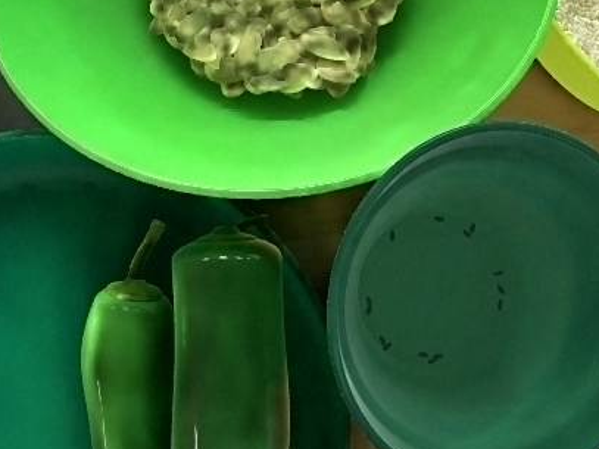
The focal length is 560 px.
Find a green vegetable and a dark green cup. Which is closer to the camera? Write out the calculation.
Green vegetable: pixel (230, 426), depth ~ 13.1 cm
Dark green cup: pixel (527, 253), depth ~ 15.3 cm
Compare the depths: 13.1 < 15.3
Closer to the camera: green vegetable
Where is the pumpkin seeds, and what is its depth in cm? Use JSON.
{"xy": [308, 31], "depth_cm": 17.0}
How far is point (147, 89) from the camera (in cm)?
17.6
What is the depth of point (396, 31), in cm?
17.6
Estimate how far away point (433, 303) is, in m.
0.18
